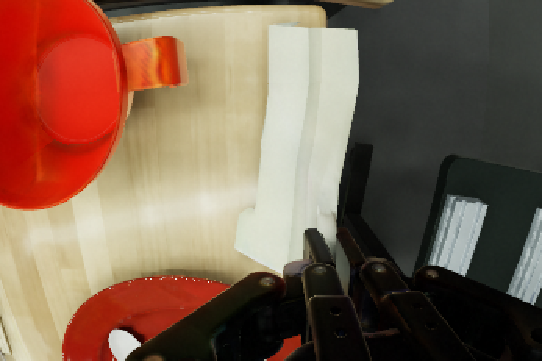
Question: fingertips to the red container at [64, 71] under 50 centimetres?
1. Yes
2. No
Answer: 1. Yes

